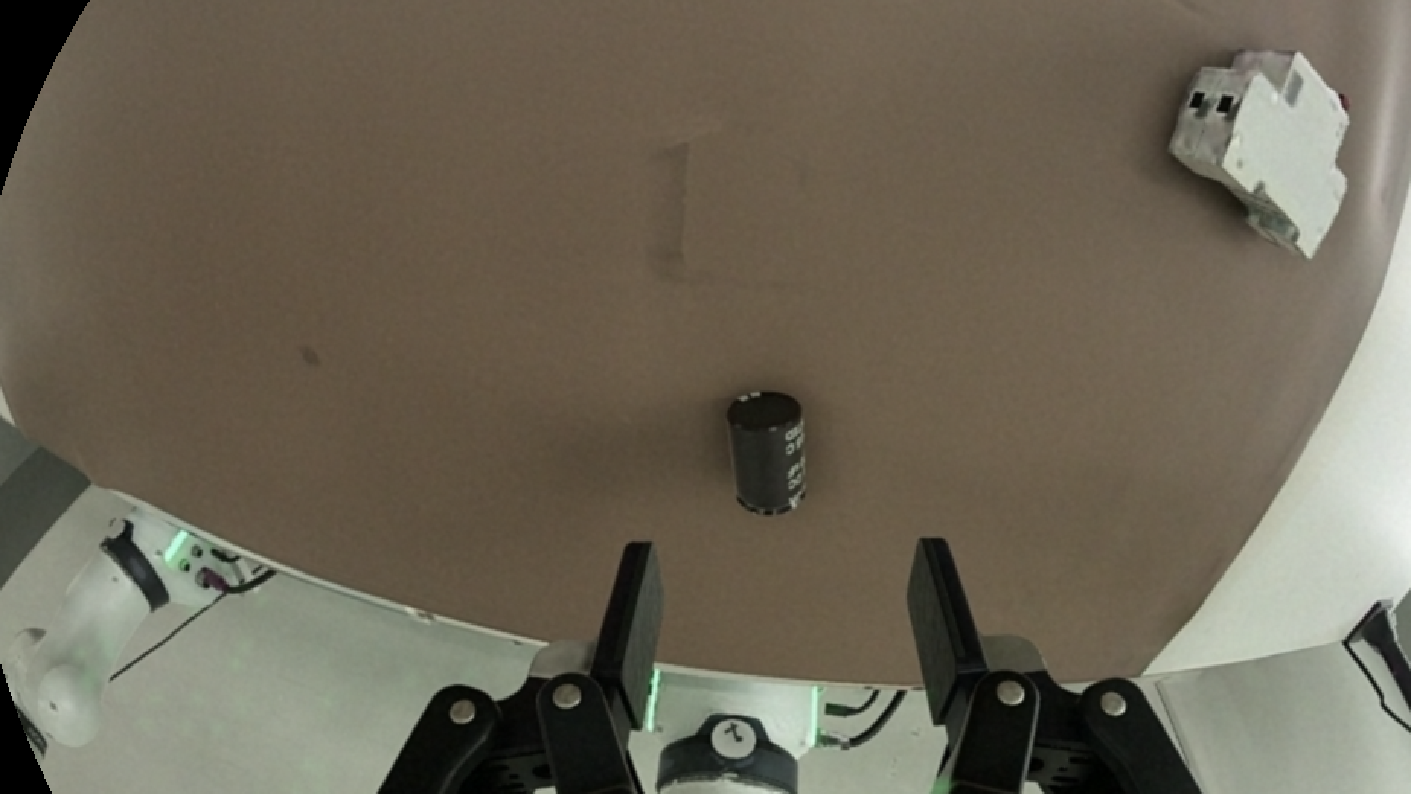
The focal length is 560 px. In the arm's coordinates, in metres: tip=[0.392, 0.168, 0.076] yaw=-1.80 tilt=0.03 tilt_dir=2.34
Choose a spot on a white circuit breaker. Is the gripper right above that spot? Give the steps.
White circuit breaker: pixel (1282, 148)
Going straight down, the gripper lands at: (786, 354)
Gap right in the picture ~ 0.185 m
Gap up in the picture ~ 0.115 m
Picture right, in the arm's axes = (cos(yaw), sin(yaw)) = (cos(-1.80), sin(-1.80)) = (-0.227, -0.974)
Picture up, in the arm's axes = (-sin(yaw), cos(yaw)) = (0.974, -0.227)
Move = gap right * picture right + gap up * picture up = 0.185 * (-0.227, -0.974) + 0.115 * (0.974, -0.227) = (0.070, -0.206) m
Target = tip + move = (0.392, 0.168) + (0.070, -0.206) = (0.462, -0.038) m
Length of the move = sqrt(0.070**2 + (-0.206)**2) = 0.218 m
Lined up (within 0.02 m)? 0.218 >= 0.02, so no
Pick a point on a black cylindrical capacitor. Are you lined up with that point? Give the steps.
Black cylindrical capacitor: pixel (765, 476)
Going straight down, the gripper lands at: (786, 354)
Gap right in the picture ~ -0.008 m
Gap up in the picture ~ -0.038 m
Picture right, in the arm's axes = (cos(yaw), sin(yaw)) = (cos(-1.80), sin(-1.80)) = (-0.227, -0.974)
Picture up, in the arm's axes = (-sin(yaw), cos(yaw)) = (0.974, -0.227)
Move = gap right * picture right + gap up * picture up = -0.008 * (-0.227, -0.974) + (-0.038) * (0.974, -0.227) = (-0.035, 0.016) m
Target = tip + move = (0.392, 0.168) + (-0.035, 0.016) = (0.357, 0.184) m
Length of the move = sqrt((-0.035)**2 + 0.016**2) = 0.038 m
Lined up (within 0.02 m)? 0.038 >= 0.02, so no
